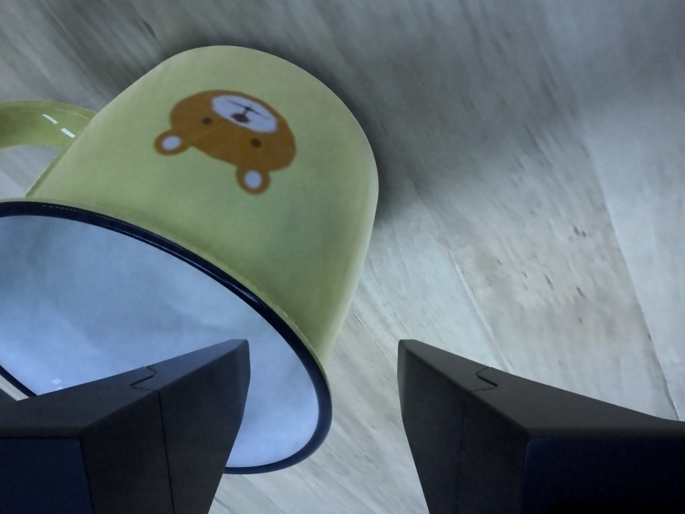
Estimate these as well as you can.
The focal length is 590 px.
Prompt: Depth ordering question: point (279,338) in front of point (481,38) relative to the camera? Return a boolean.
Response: false

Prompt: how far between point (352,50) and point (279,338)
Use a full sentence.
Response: The actual distance between point (352,50) and point (279,338) is close to 3.5 inches.

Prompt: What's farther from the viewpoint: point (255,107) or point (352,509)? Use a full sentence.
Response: Of point (255,107) and point (352,509), the more remote from the camera is point (352,509).

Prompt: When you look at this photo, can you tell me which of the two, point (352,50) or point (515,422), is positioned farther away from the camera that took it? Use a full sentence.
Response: For point (352,50) versus point (515,422), the deeper object is point (352,50).

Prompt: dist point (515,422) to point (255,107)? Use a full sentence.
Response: In the real scene, point (515,422) and point (255,107) are separated by 3.9 inches, point to point.

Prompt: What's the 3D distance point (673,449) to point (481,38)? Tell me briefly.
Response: Straight-line distance, point (673,449) to point (481,38): 4.6 inches.

